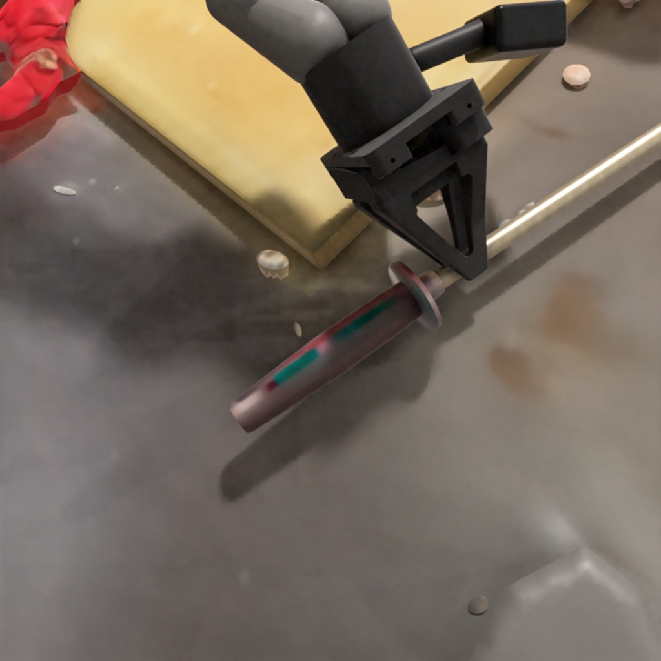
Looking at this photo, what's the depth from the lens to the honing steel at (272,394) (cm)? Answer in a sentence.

The distance between the lens and the honing steel at (272,394) is 34.0 cm.

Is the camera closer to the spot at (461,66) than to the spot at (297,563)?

no

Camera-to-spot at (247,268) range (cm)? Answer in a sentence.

The spot at (247,268) is at a depth of 43.3 cm.

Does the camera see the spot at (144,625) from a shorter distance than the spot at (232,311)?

yes

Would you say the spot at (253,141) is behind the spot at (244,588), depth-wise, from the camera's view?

yes

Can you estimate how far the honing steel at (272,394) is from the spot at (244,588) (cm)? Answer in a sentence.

The segment joining the spot at (244,588) and the honing steel at (272,394) has a length of 11.2 cm.

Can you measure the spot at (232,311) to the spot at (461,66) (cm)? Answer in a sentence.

A string stretched from the spot at (232,311) to the spot at (461,66) would measure 23.7 cm.

